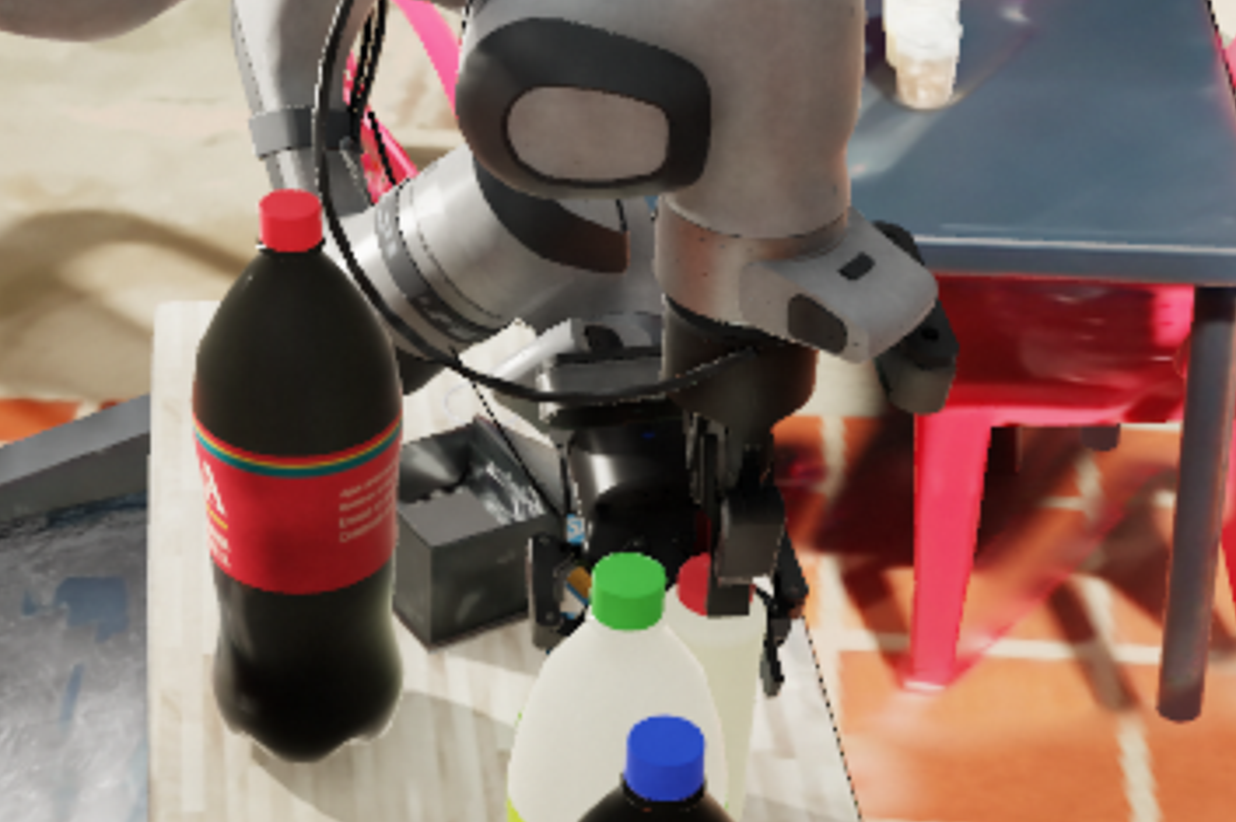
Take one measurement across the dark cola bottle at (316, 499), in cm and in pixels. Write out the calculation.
True size ≈ 9.5 cm
Edge pixels: (206, 505), (394, 496)
Size in the image = √((394 - 206)² + (505 - 496)²) = 188 px
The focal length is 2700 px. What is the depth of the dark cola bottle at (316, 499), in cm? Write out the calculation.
Depth = focal length · true size / size in the image = 2700 · 9.5 / 188 = 136.4 cm
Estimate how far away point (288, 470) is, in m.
1.340
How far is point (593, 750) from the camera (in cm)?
110.8
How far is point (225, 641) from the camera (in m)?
1.445
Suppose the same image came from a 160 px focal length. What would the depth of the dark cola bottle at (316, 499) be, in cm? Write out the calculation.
Depth = focal length · true size / size in the image = 160 · 9.5 / 188 = 8.1 cm
